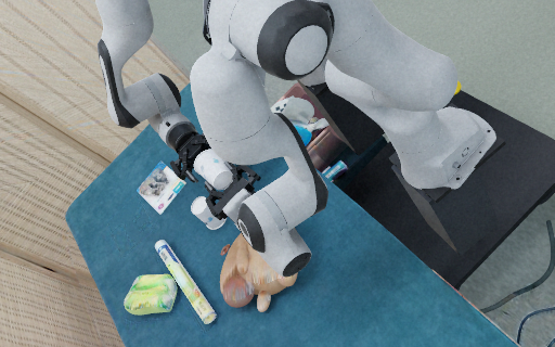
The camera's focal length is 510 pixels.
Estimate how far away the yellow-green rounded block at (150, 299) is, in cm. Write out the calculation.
Physical size ≈ 10.1 cm
Endpoints: (150, 275), (150, 313)
Size in the image = 313 - 275 = 38 px
Depth = focal length × physical size / size in the image = 510 × 10.1 / 38 = 135.6 cm
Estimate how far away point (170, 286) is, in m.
1.36
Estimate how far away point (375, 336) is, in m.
1.07
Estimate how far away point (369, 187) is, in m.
1.91
